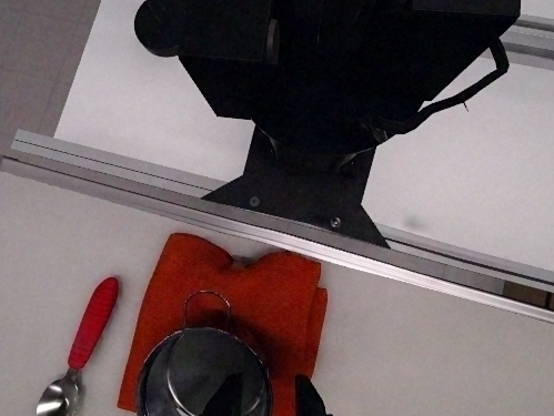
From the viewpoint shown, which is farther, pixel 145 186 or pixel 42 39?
pixel 42 39

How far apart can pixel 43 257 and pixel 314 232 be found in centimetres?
80.4

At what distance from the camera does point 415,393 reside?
0.194 meters

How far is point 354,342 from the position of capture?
202mm

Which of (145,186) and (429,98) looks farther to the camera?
(145,186)

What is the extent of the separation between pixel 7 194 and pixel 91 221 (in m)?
0.098

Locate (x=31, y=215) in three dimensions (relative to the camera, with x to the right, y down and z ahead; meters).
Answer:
(-0.246, 0.007, 0.237)

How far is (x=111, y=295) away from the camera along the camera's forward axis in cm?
21.1

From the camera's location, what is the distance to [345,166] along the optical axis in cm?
19.2

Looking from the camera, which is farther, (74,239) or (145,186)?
(145,186)

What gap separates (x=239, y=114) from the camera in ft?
0.429

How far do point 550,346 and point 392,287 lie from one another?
0.129m

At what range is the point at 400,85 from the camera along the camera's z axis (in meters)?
0.112

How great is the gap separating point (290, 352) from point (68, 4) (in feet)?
5.825

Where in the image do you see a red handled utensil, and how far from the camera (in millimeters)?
[62, 401], 213 millimeters

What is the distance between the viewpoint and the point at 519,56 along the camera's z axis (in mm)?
239

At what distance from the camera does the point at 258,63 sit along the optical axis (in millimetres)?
89

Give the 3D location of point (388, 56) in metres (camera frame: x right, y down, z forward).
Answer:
(0.045, -0.062, 0.095)
